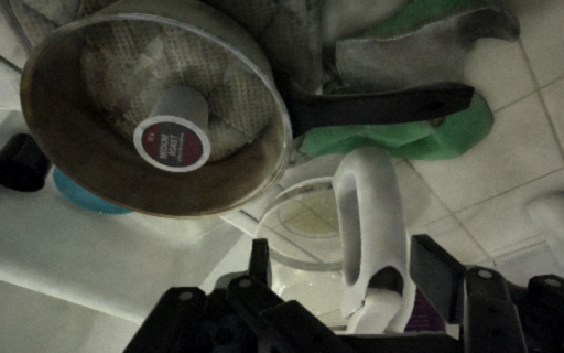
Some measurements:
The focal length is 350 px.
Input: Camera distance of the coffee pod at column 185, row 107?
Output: 0.230 m
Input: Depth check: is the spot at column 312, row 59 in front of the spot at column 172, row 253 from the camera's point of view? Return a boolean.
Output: True
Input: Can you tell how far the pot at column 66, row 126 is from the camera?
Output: 0.235 m
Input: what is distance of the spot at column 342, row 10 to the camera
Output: 0.223 m
